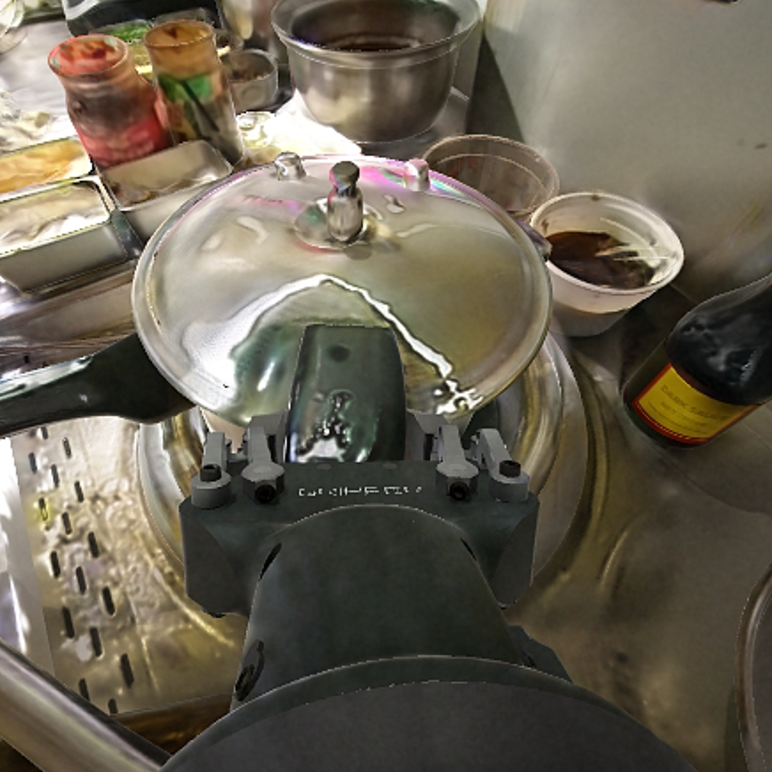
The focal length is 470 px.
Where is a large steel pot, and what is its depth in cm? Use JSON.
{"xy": [388, 84], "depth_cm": 57.8}
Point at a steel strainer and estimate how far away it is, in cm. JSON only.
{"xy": [41, 716], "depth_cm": 22.3}
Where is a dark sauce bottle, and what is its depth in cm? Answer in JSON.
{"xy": [682, 406], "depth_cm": 39.8}
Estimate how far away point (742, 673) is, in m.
0.283
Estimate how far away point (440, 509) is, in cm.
11.6
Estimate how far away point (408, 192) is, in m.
0.332
